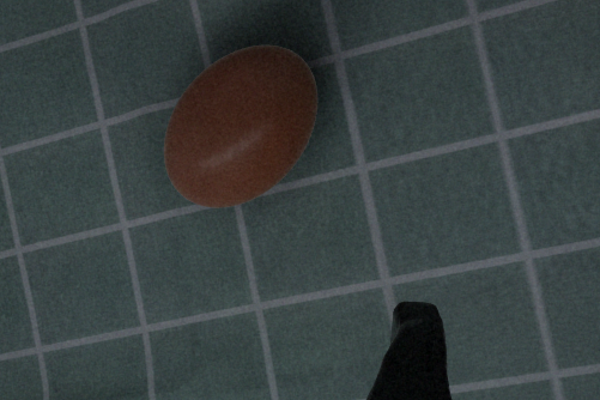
gripper tip distance to the brown egg near 247,155: 0.122 metres
